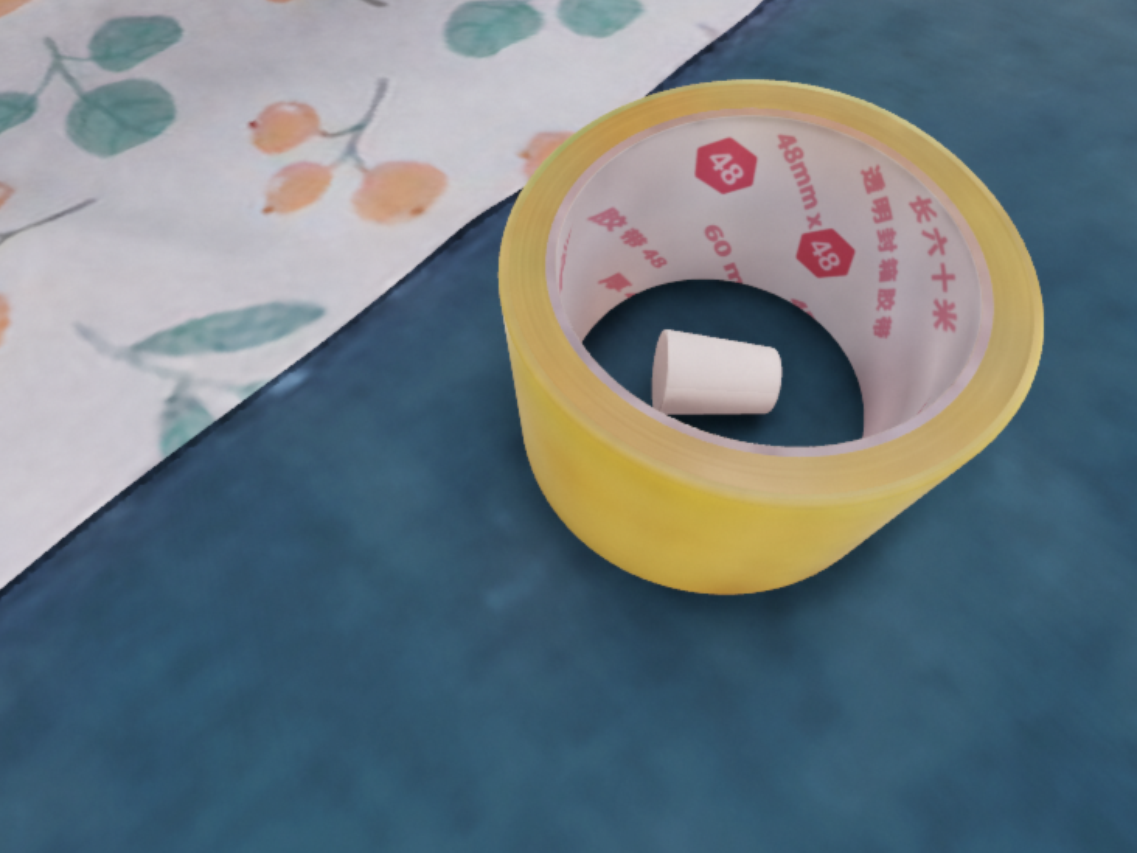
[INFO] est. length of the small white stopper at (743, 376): 0.03 meters
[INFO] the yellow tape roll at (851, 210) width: 0.10 meters
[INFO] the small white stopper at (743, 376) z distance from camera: 0.15 meters
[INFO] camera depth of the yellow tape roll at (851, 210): 0.15 meters
